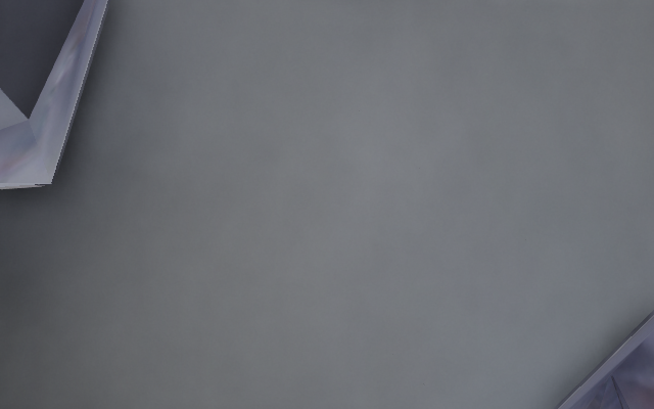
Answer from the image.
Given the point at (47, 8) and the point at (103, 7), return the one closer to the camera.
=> the point at (103, 7)
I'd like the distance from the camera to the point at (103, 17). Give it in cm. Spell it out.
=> thirteen centimetres
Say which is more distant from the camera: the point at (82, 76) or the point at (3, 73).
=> the point at (3, 73)
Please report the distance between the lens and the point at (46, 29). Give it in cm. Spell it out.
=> sixteen centimetres
